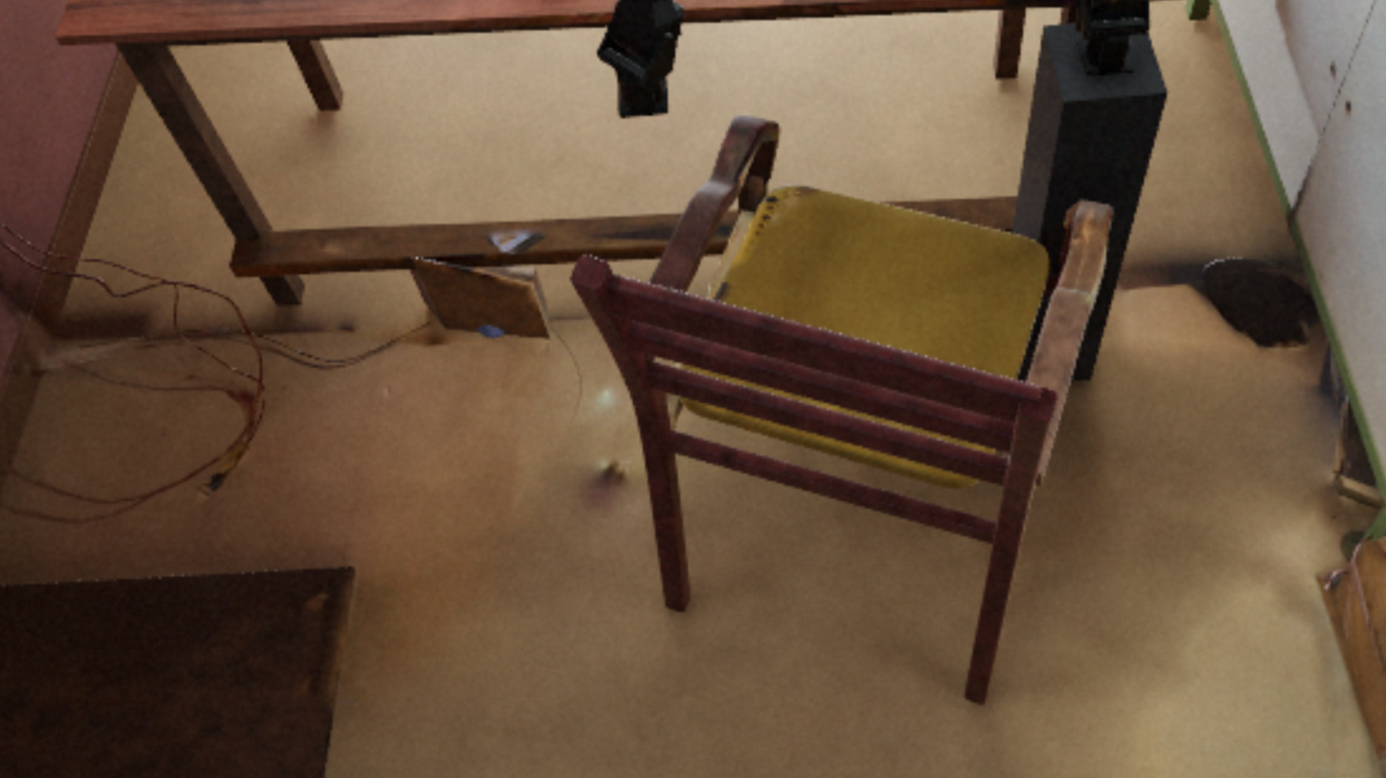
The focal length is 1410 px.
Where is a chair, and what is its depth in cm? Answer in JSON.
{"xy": [822, 278], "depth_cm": 202.7}
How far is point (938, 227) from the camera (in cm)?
207.0
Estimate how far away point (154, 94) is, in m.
2.110
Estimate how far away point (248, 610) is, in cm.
223.1
